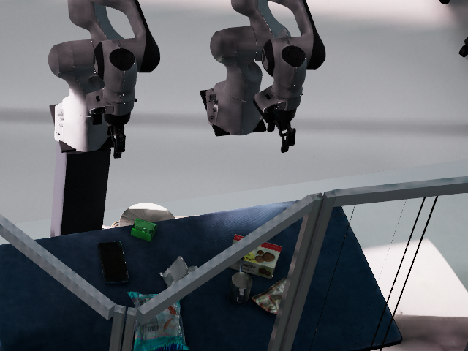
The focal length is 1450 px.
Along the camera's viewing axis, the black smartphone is 4.50m out.
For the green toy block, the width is 0.07m.
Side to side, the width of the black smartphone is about 0.08m.
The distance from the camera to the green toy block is 4.53m.
